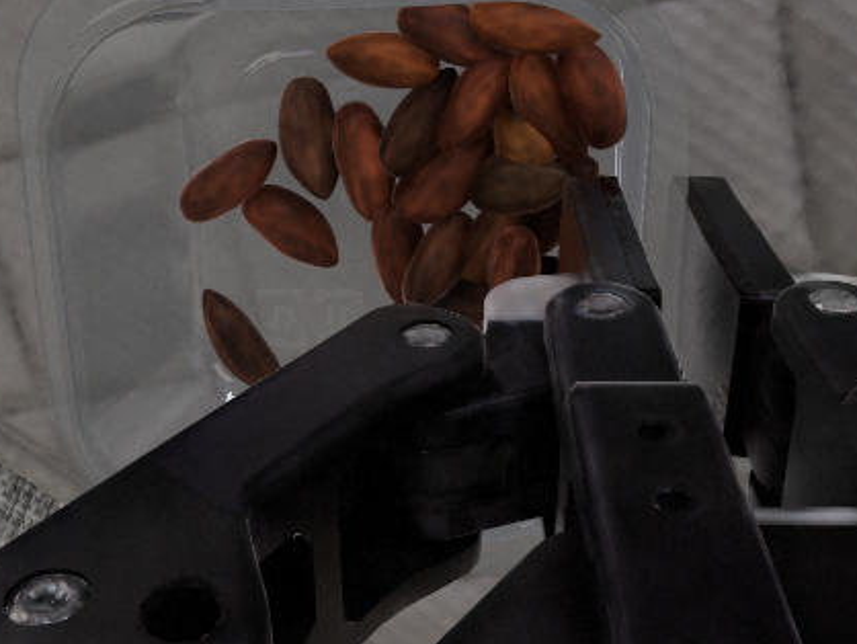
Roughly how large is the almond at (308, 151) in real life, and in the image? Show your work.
Actual size ≈ 1.8 cm
Edge pixels: (303, 75), (311, 194)
Size in the image = √((311 - 303)² + (194 - 75)²) = 119 px
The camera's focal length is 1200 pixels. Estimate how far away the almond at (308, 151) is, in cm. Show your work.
Depth = focal length · actual size / size in the image = 1200 · 1.8 / 119 = 18.2 cm
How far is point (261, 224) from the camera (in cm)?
18.6
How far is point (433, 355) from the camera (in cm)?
11.5
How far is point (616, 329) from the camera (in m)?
0.12
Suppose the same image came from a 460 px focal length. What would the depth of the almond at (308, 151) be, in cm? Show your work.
Depth = focal length · actual size / size in the image = 460 · 1.8 / 119 = 7.0 cm
